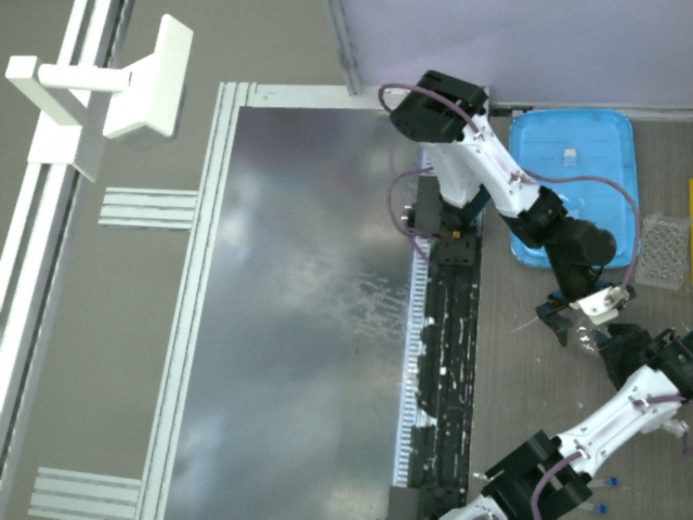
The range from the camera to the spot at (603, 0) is 3.9 feet.
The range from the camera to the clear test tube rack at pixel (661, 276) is 4.1 feet.
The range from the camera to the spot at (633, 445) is 4.0 feet.
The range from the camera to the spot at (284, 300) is 4.6 feet.
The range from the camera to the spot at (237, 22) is 8.5 feet.
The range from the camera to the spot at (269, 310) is 4.6 feet.
